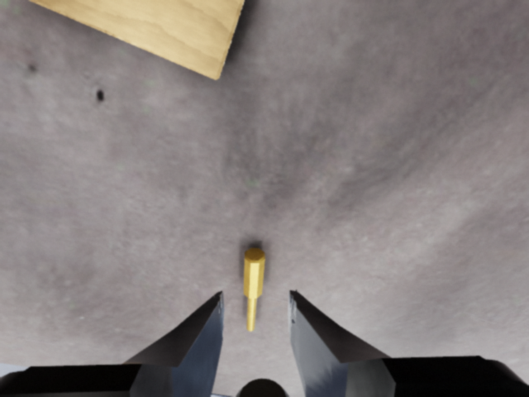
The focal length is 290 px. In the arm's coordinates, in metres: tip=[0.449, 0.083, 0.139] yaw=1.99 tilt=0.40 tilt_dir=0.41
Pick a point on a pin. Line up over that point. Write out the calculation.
Pin: at (250, 288)
Spot straight below the gripper: (255, 240)
Error right in the image ≈ -0.003 m
Error up in the image ≈ -0.027 m
Image right, in the arm's axes = (cos(yaw), sin(yaw)) = (cos(1.99), sin(1.99)) = (-0.407, 0.913)
Image up, in the arm's axes = (-sin(yaw), cos(yaw)) = (-0.913, -0.407)
Move = error right · image right + error up · image up = -0.003 · (-0.407, 0.913) + (-0.027) · (-0.913, -0.407) = (0.026, 0.008) m
Goal = tip + move = (0.449, 0.083) + (0.026, 0.008) = (0.475, 0.091) m
Length of the move = √(0.026² + 0.008²) = 0.027 m
Lined up to begin with (within 0.02 m)? 0.027 ≥ 0.02, so no
